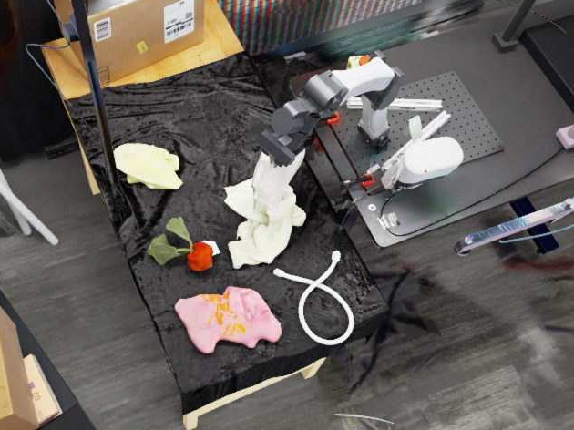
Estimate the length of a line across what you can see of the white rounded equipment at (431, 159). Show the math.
True size ≈ 21.2 cm
Edge pixels: (382, 176), (461, 150)
Size in the image = √((461 - 382)² + (176 - 150)²) = 83 px
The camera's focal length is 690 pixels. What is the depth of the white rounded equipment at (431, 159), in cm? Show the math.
Distance from the camera = focal length · true size / size in the image = 690 · 21.2 / 83 = 176.2 cm
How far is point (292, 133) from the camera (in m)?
1.553
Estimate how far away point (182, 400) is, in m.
1.740
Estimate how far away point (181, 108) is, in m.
2.098
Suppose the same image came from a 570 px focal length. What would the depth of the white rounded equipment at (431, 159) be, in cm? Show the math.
Distance from the camera = focal length · true size / size in the image = 570 · 21.2 / 83 = 145.6 cm
